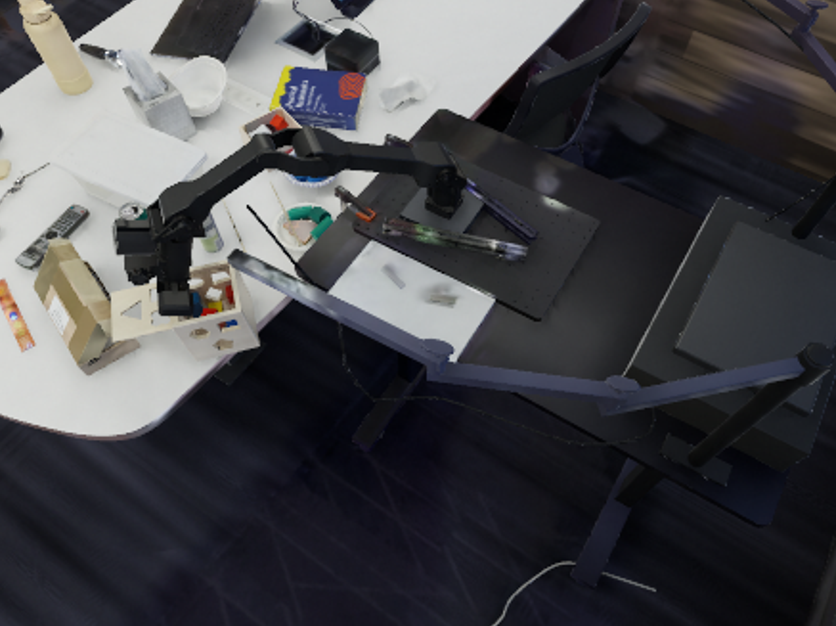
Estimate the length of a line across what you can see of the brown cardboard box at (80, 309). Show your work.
Physical size ≈ 27.8 cm
Edges: (46, 252), (112, 361)
Size in pixels = √((112 − 46)² + (361 − 252)²) = 127 px
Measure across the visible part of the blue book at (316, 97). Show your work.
Physical size ≈ 25.0 cm
Edges: (273, 93), (363, 102)
Size in pixels = √((363 − 273)² + (102 − 93)²) = 90 px
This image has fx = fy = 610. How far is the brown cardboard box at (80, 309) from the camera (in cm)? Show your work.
Depth = focal length × physical size ÷ size in pixels = 610 × 27.8 ÷ 127 = 133.5 cm
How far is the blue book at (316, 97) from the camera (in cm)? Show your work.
Depth = focal length × physical size ÷ size in pixels = 610 × 25.0 ÷ 90 = 169.4 cm
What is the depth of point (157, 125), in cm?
157.0
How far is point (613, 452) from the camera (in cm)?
203.8
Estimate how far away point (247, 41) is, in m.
1.863
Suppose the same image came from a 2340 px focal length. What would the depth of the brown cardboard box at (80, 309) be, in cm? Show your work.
Depth = focal length × physical size ÷ size in pixels = 2340 × 27.8 ÷ 127 = 512.2 cm
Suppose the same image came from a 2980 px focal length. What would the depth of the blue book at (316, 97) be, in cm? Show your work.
Depth = focal length × physical size ÷ size in pixels = 2980 × 25.0 ÷ 90 = 827.8 cm
